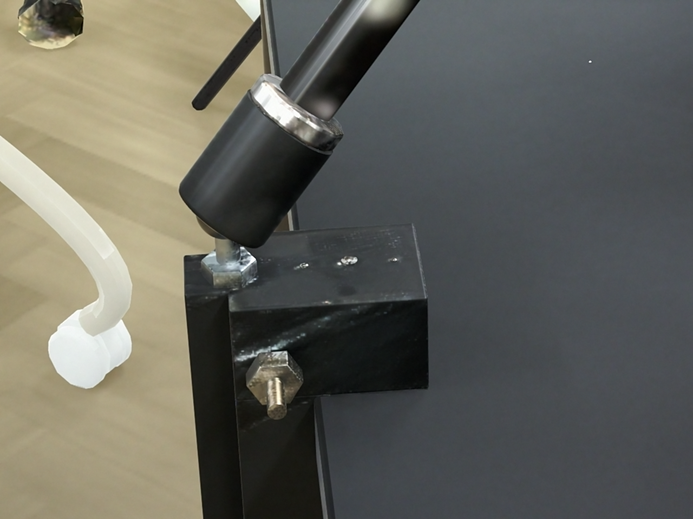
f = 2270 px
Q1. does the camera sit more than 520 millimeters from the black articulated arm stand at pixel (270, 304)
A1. Yep

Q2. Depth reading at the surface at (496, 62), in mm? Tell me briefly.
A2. Looks like 923 millimeters.

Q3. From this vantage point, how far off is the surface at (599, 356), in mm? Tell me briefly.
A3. 750 millimeters, roughly.

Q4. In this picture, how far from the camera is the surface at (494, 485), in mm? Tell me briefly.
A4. The surface at (494, 485) sits about 695 millimeters away.

